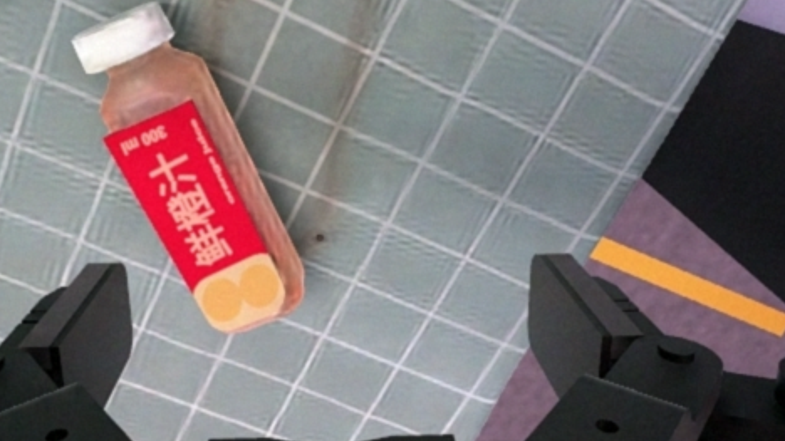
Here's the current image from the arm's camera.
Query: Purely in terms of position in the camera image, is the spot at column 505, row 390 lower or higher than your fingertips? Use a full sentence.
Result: The spot at column 505, row 390 is lower in the camera image.
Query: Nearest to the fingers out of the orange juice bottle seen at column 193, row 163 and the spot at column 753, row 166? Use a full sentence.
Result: The orange juice bottle seen at column 193, row 163, it's closer.
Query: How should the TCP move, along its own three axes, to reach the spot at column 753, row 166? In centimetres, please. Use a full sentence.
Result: Move the gripper 28.4 cm right, 5.3 cm down and 30.0 cm forward.
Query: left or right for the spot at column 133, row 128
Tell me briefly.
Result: The spot at column 133, row 128? left.
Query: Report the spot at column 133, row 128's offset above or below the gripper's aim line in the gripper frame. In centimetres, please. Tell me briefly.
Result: Around 0.6 cm up, I think.
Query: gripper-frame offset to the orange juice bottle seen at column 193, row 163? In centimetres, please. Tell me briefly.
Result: Shift 5.7 cm left, 1.0 cm down and 14.6 cm forward.
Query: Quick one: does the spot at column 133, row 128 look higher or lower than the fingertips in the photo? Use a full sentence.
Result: The spot at column 133, row 128 is higher in the photo.
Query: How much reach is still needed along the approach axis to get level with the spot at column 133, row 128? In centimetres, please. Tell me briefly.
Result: 14.4 cm or so.
